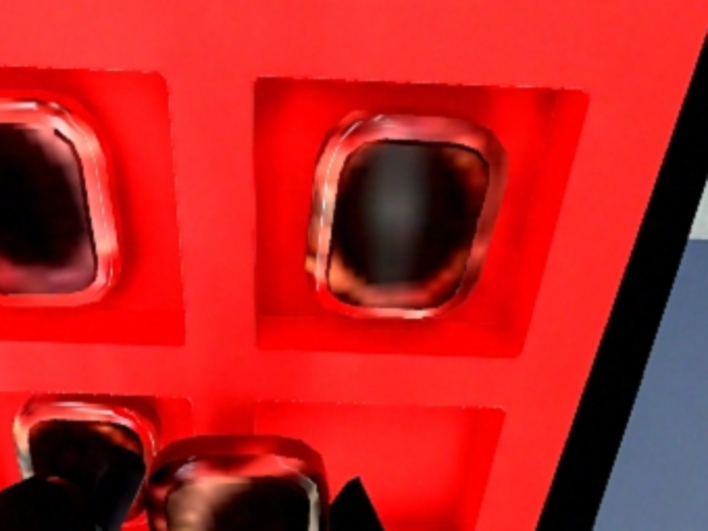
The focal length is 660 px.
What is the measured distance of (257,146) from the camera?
0.12 m

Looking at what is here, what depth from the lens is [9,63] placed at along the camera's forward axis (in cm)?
9.4

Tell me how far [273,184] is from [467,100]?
0.04 m

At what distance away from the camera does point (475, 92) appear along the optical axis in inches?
4.64

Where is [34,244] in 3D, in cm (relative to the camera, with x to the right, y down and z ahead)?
(-5.7, -0.4, 11.1)

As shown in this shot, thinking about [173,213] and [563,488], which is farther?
[563,488]

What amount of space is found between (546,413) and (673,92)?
6.5cm

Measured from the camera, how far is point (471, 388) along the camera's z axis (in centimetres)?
13.6

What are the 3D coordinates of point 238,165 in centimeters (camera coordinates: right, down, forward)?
(-1.9, -1.6, 10.6)

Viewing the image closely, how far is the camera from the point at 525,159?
0.12 meters

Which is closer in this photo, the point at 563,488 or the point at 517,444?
the point at 517,444

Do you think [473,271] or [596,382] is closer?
[473,271]

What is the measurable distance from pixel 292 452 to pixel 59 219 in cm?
5.7

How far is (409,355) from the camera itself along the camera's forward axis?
13.0cm

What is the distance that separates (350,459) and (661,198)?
8.8 cm

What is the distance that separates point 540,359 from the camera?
13.4 cm

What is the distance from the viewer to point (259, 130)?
116 mm

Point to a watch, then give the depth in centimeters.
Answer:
(232, 496), 10.9 centimeters
